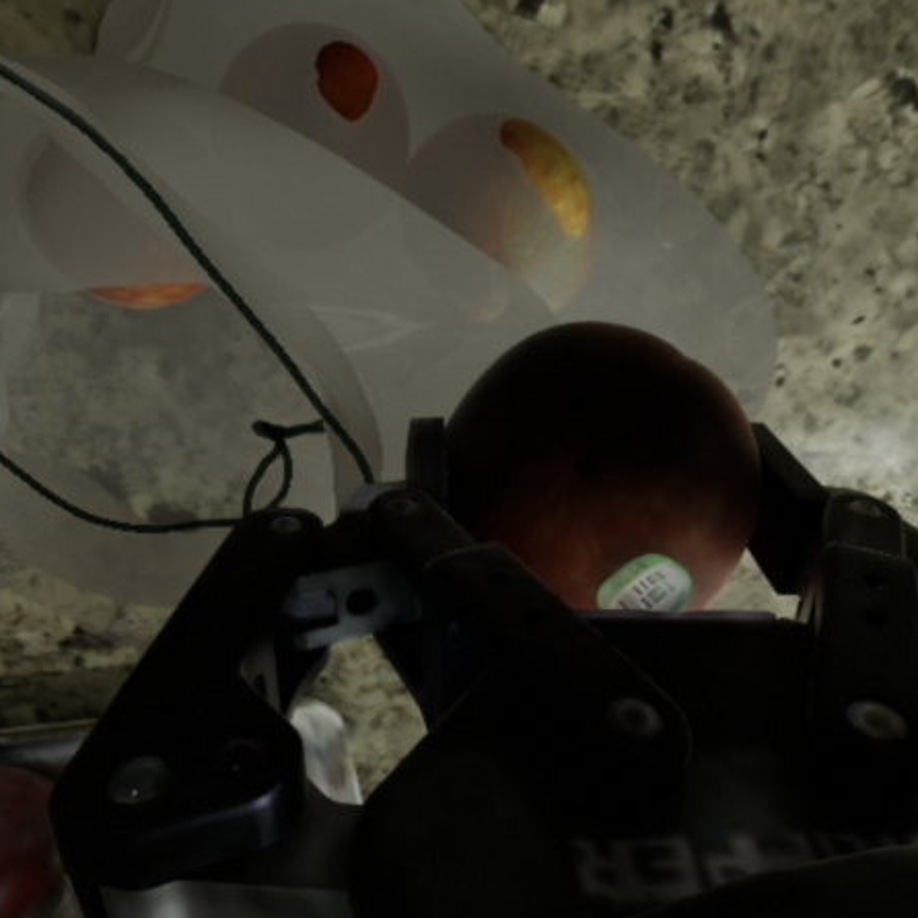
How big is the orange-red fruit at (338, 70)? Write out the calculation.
Physical span: about 2.1 cm
Endpoints: (319, 51), (370, 102)
Span in pixels = sqrt((370 - 319)^2 + (102 - 51)^2) = 72 px
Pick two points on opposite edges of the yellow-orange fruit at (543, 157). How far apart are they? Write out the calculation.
Physical span: about 3.9 cm
Endpoints: (516, 119), (586, 218)
Span in pixels = sqrt((586 - 516)^2 + (218 - 119)^2) = 121 px
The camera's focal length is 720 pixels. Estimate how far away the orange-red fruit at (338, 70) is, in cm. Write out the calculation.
Distance from the camera = focal length * physical span / span in pixels = 720 * 2.1 / 72 = 21.0 cm
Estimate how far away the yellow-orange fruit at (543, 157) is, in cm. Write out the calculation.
Distance from the camera = focal length * physical span / span in pixels = 720 * 3.9 / 121 = 23.2 cm
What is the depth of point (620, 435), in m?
0.128
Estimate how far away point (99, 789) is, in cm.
7.0
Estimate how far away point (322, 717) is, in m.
0.365
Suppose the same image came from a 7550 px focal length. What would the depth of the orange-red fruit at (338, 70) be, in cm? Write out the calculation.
Distance from the camera = focal length * physical span / span in pixels = 7550 * 2.1 / 72 = 220.2 cm
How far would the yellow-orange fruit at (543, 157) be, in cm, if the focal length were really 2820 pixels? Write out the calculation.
Distance from the camera = focal length * physical span / span in pixels = 2820 * 3.9 / 121 = 90.9 cm
